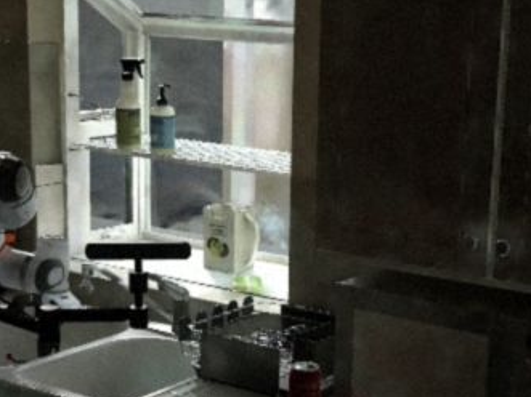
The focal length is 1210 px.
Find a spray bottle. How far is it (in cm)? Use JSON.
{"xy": [130, 122], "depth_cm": 327.9}
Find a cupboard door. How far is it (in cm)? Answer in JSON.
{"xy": [393, 82], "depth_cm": 218.2}
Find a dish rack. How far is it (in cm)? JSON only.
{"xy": [257, 359], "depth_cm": 261.1}
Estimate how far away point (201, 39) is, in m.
3.478
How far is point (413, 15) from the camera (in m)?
2.135
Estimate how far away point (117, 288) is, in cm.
324.7
